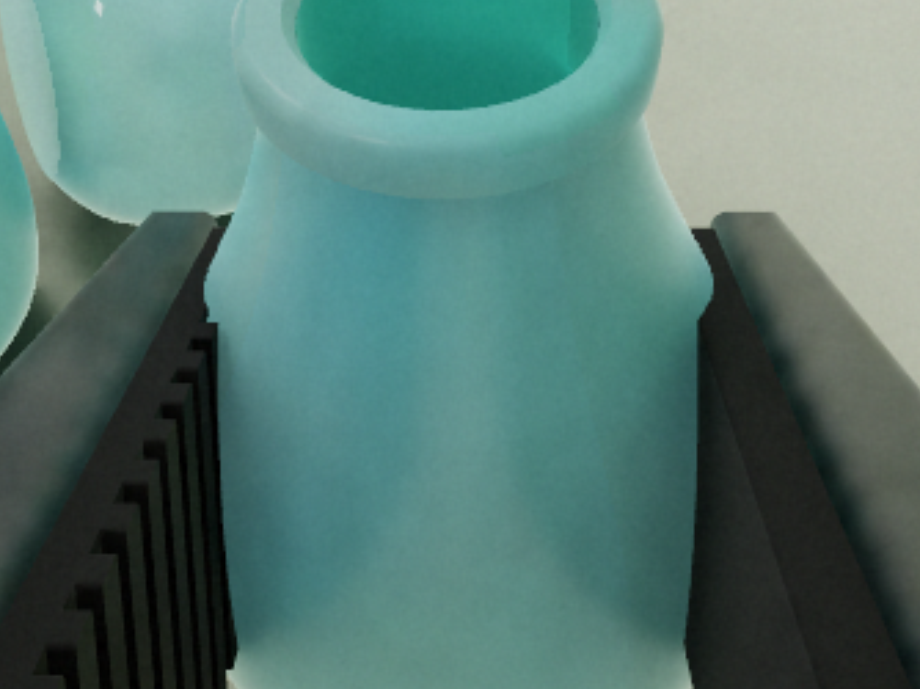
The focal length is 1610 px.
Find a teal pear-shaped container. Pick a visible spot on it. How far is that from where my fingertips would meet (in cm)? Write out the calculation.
Where the fingertips would meet: at (464, 377), depth ≈ 10.5 cm
Teal pear-shaped container: at (483, 599), depth ≈ 8.3 cm
Ahead = object depth - fingertip depth = 8.3 - 10.5 = -2.2 cm
Right of the fingertips ≈ 0.1 cm
Down from the fingertips ≈ 1.0 cm
Distance = sqrt(ahead^2 + right^2 + down^2) = sqrt((-2.2)^2 + 0.1^2 + 1.0^2) = 2.4 cm
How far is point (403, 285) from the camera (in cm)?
7.6
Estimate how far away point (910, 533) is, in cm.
6.2
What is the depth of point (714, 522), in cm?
8.0
